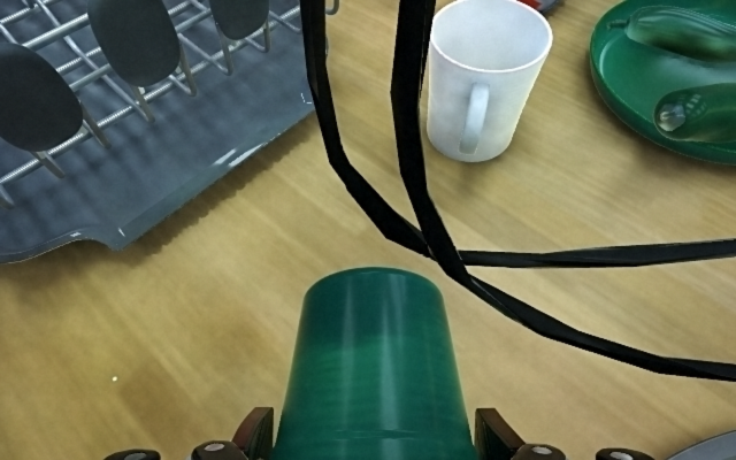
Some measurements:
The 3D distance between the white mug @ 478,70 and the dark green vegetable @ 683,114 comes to 12.8 cm.
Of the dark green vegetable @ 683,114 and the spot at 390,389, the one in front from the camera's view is the spot at 390,389.
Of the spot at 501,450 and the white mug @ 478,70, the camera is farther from the white mug @ 478,70.
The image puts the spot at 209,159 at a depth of 31.2 cm.
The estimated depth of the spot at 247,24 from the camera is 27.7 cm.
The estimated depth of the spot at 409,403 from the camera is 13.7 cm.
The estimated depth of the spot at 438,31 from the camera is 29.4 cm.
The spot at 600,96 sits 35.1 cm from the camera.
